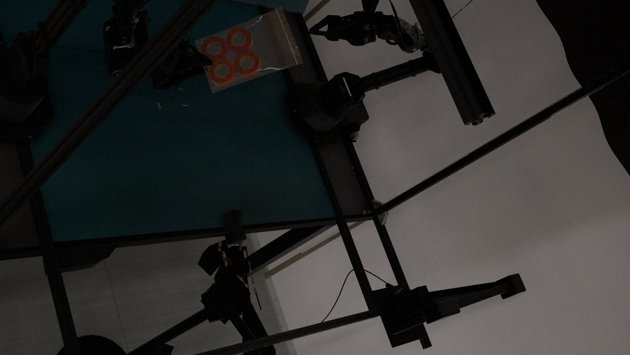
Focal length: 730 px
The distance between the lens and the clear zip bag at column 236, row 59 is 1.64 meters.
For the spot at column 390, row 74 versus the spot at column 74, row 75, the deeper object is the spot at column 390, row 74.
In camera coordinates, the spot at column 356, row 212 has a depth of 2.13 meters.
The camera depth at the spot at column 361, row 41 is 1.68 meters.
The direct distance between the spot at column 356, row 212 and the clear zip bag at column 236, row 59 works out to 0.68 meters.
The camera sees the spot at column 254, row 180 at a depth of 1.90 meters.
The spot at column 191, row 163 lies at roughly 1.78 meters from the camera.
